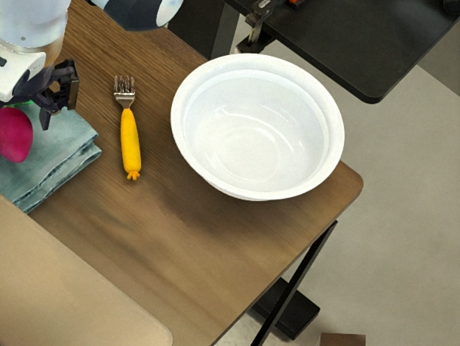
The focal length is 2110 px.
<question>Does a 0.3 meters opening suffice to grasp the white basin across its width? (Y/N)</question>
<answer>Y.</answer>
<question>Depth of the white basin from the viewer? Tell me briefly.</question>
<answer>Roughly 2.60 meters from the viewpoint.</answer>
